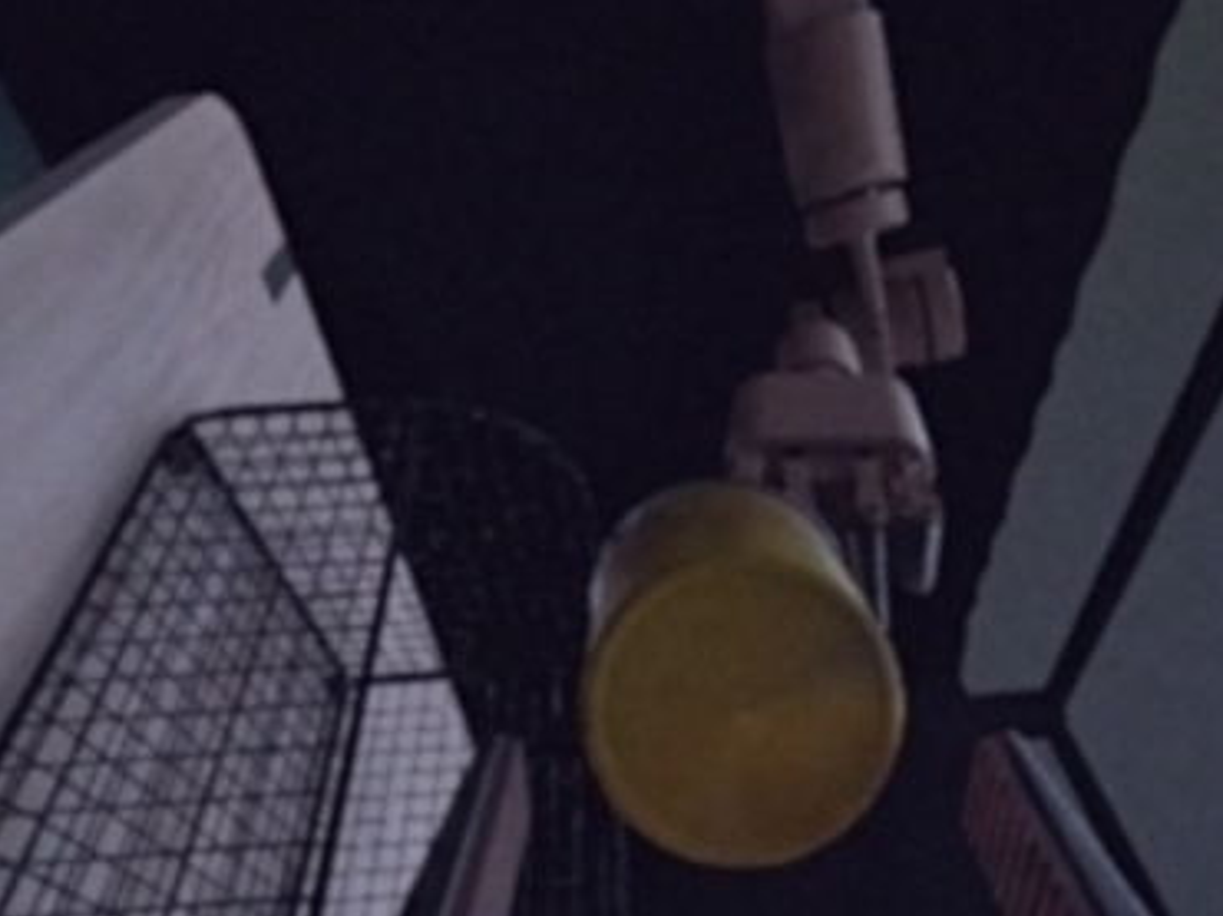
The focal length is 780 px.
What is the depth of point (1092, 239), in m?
1.336
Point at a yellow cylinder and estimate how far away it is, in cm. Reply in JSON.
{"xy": [735, 765], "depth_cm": 14.6}
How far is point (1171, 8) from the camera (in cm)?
111.4
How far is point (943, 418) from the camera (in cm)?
159.0
